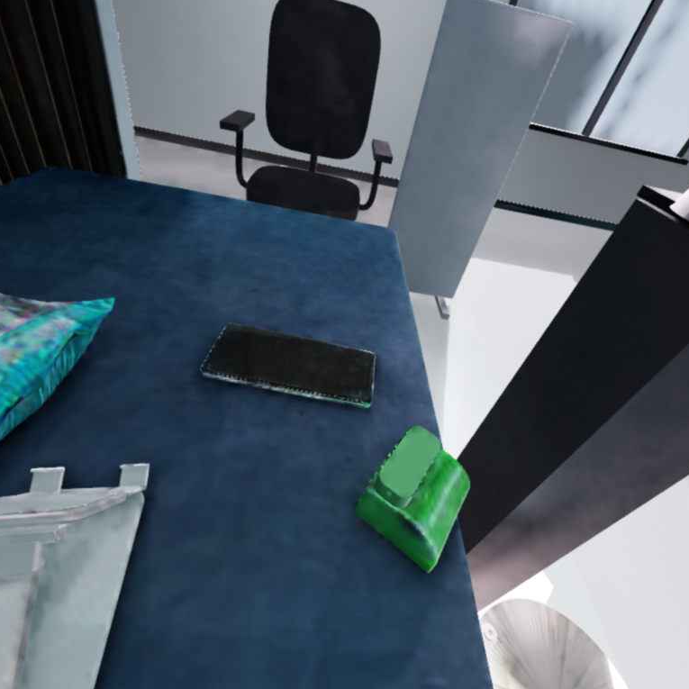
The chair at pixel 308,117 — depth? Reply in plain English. 61.0 inches from the camera.
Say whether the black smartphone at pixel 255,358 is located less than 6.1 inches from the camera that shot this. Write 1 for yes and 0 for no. 0
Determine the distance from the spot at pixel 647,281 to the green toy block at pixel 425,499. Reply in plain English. ~10.6 inches
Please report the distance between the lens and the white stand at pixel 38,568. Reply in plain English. The camera is 6.7 inches from the white stand at pixel 38,568.
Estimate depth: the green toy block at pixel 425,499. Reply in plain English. I'd say 9.5 inches.
